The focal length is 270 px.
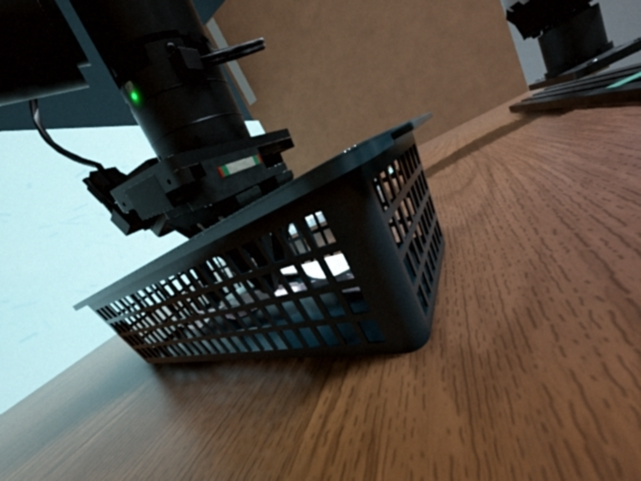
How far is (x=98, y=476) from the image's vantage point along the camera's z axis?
0.131 m

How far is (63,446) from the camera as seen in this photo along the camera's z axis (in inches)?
7.10

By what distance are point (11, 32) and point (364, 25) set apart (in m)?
0.999

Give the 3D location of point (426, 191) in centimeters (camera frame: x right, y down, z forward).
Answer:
(6.1, -2.8, 15.6)

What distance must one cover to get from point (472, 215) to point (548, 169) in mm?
70

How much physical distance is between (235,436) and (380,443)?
0.064m

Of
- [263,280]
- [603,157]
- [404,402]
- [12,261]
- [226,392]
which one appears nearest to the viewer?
[404,402]

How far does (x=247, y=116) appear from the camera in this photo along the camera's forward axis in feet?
4.831

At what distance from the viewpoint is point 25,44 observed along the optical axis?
0.372ft

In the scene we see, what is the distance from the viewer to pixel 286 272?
0.608ft

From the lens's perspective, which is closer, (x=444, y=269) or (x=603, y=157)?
(x=444, y=269)

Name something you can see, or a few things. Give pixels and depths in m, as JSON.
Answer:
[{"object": "dark plastic container", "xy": [359, 229], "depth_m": 0.086}]

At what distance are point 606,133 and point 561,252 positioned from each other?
17.5 centimetres

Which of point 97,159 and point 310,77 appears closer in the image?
point 97,159

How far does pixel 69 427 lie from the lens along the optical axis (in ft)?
0.671

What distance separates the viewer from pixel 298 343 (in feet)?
0.489

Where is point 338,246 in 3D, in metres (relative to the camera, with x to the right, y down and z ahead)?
(0.006, 0.002, 0.092)

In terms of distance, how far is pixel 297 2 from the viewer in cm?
90.2
